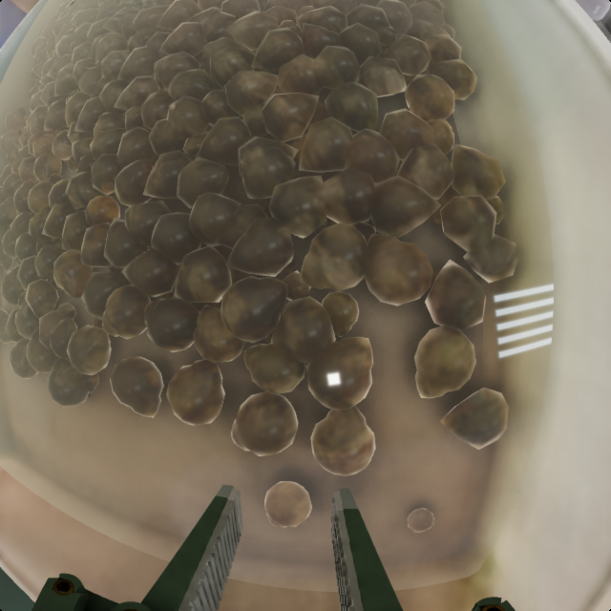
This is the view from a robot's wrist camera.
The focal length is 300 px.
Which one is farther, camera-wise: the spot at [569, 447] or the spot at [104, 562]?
the spot at [104, 562]
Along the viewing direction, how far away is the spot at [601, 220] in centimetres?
~5.1 centimeters
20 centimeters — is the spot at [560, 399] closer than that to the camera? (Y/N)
Y
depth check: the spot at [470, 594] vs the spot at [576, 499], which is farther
the spot at [470, 594]
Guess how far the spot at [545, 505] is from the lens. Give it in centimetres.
~6.3 centimeters
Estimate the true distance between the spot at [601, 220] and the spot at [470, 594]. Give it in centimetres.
~16.0 centimeters
